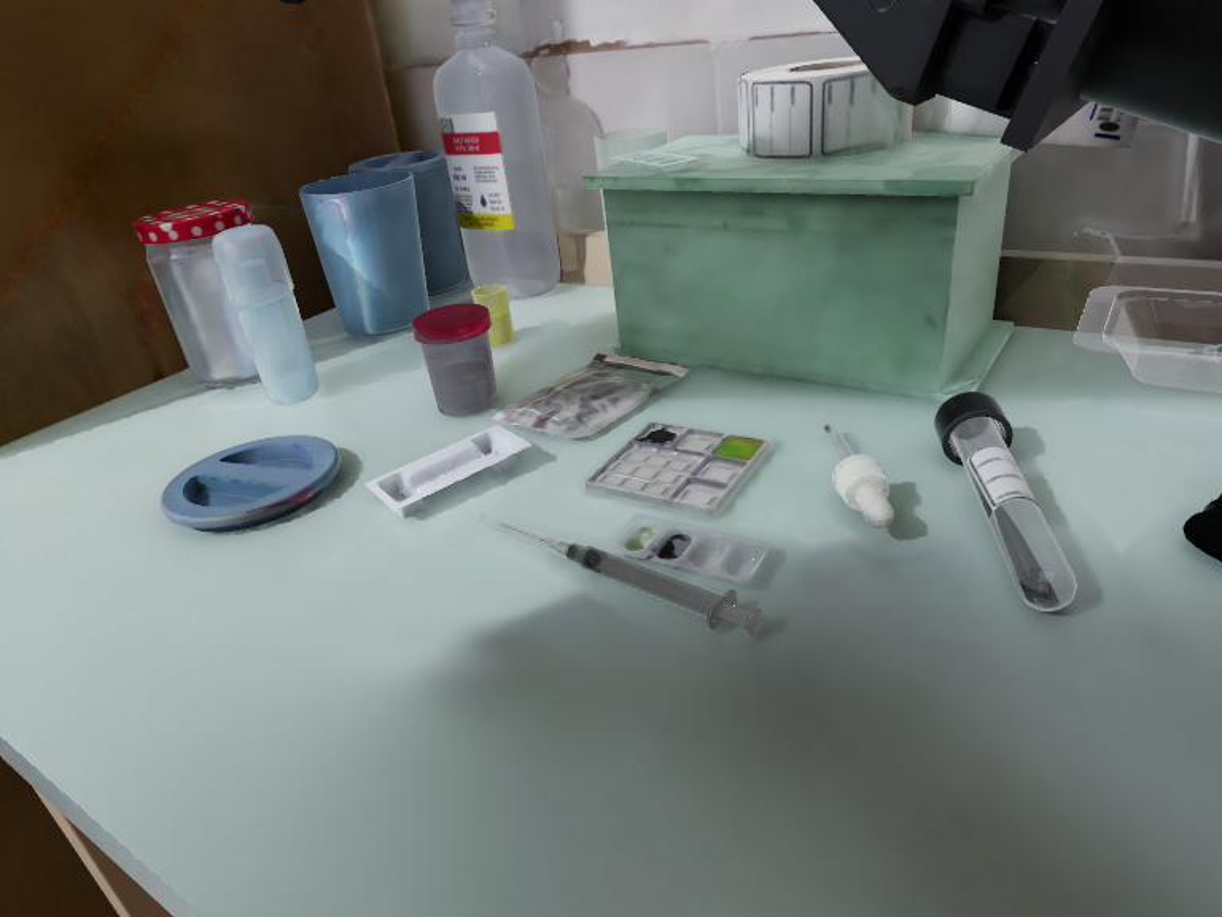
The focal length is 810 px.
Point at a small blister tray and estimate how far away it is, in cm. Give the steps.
Location: (640, 543)
Edges: (619, 532), (760, 563)
Apparent size = sqrt((760 - 619)^2 + (563 - 532)^2) = 144 px
Actual size ≈ 6.3 cm
Depth = focal length * actual size / apparent size = 810 * 6.3 / 144 = 35.4 cm
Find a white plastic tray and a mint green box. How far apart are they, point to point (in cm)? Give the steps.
White plastic tray: pixel (471, 459), depth ≈ 44.2 cm
Mint green box: pixel (716, 255), depth ≈ 48.7 cm
Offset in the image plane ≈ 18.5 cm
Depth offset = 48.7 - 44.2 = 4.5 cm
Total distance = sqrt(offset in the image plane^2 + depth offset^2) = sqrt(18.5^2 + 4.5^2) = 19.0 cm
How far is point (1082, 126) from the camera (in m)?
0.44
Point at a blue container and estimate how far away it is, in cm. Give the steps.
Location: (376, 290)
Edges: (354, 173), (374, 335)
Apparent size = sqrt((374 - 354)^2 + (335 - 173)^2) = 163 px
Actual size ≈ 14.0 cm
Depth = focal length * actual size / apparent size = 810 * 14.0 / 163 = 69.6 cm
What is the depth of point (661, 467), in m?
0.42
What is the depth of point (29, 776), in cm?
30.4
